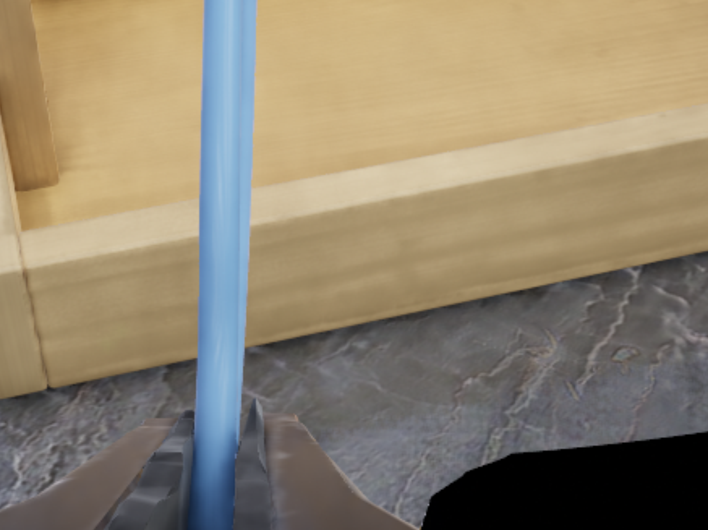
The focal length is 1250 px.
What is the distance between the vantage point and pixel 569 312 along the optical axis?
41.0 cm

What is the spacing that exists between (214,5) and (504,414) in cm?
27.5

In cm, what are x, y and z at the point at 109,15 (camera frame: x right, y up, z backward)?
(-10.5, 10.7, -53.0)

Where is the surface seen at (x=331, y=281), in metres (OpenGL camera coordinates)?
(-0.007, -0.005, -0.385)

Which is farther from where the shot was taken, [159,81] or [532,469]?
[159,81]

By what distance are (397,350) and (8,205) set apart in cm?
12.8

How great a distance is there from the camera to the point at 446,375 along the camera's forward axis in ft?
1.277

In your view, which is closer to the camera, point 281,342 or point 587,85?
point 281,342

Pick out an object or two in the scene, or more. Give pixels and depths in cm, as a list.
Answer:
- thin blue hanger [221, 211]: 11.2 cm

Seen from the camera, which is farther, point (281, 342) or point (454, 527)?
point (281, 342)

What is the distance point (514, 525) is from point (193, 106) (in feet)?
1.548

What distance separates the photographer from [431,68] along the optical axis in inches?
19.82

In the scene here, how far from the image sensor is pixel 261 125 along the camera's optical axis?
18.67 inches

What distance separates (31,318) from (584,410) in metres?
0.165

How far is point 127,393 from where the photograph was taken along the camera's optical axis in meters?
0.381

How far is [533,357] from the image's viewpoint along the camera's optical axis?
1.297 feet

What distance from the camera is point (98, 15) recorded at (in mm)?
530

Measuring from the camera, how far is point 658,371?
15.44 inches
